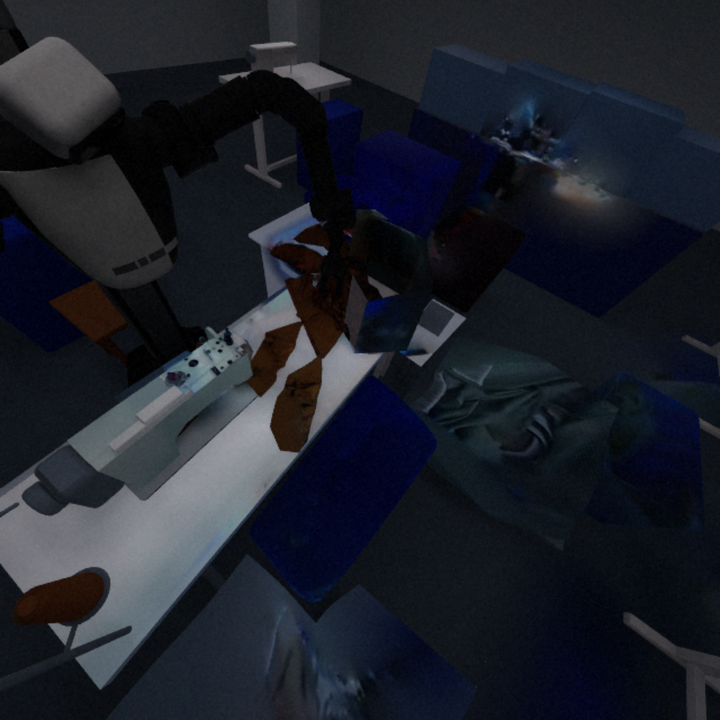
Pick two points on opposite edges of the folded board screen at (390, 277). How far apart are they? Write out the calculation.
Real span ~ 49.9 cm
Edges: (385, 352), (394, 225)
Apparent span = sqrt((394 - 385)**2 + (352 - 225)**2) = 127 px
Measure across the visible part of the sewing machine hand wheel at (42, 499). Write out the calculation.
Real span ~ 7.4 cm
Edges: (28, 488), (58, 512)
Apparent span = sqrt((58 - 28)**2 + (512 - 488)**2) = 38 px
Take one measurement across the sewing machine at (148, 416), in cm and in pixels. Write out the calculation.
Real span ~ 26.3 cm
Edges: (125, 390), (188, 461)
Apparent span = sqrt((188 - 125)**2 + (461 - 390)**2) = 95 px
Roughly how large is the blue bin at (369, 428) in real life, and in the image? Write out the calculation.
Real span ~ 65.9 cm
Edges: (279, 572), (409, 407)
Apparent span = sqrt((409 - 279)**2 + (572 - 407)**2) = 210 px
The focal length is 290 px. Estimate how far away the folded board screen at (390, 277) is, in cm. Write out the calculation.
Distance = focal length * real span / apparent span = 290 * 49.9 / 127 = 113.9 cm
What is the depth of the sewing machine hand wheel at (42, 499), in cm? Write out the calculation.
Distance = focal length * real span / apparent span = 290 * 7.4 / 38 = 56.5 cm
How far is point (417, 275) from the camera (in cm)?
114.9
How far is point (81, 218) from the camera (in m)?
0.603
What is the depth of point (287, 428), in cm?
91.8
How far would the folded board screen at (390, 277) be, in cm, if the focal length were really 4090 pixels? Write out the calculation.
Distance = focal length * real span / apparent span = 4090 * 49.9 / 127 = 1607.0 cm
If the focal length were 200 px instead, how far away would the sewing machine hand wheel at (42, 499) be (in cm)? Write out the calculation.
Distance = focal length * real span / apparent span = 200 * 7.4 / 38 = 38.9 cm
